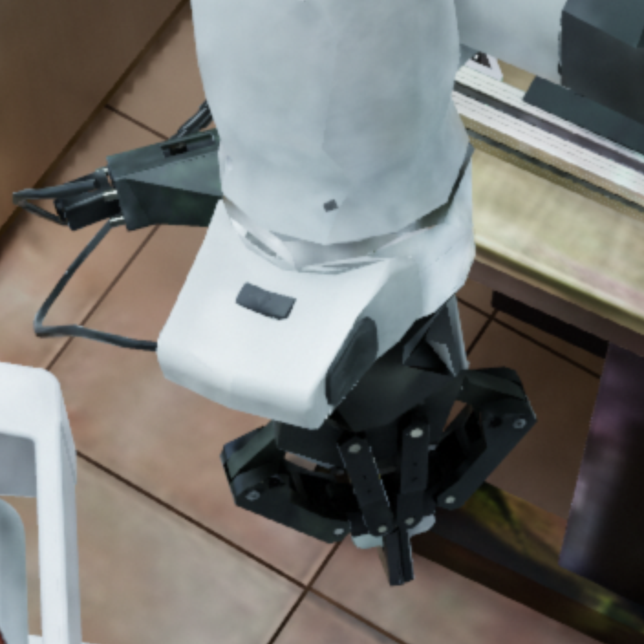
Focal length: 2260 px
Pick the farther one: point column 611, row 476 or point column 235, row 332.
Of point column 611, row 476 and point column 235, row 332, the camera is farther from point column 611, row 476.
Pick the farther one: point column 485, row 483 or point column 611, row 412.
Of point column 485, row 483 and point column 611, row 412, the camera is farther from point column 485, row 483.
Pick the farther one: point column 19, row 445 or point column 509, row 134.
Of point column 19, row 445 and point column 509, row 134, the camera is farther from point column 509, row 134.
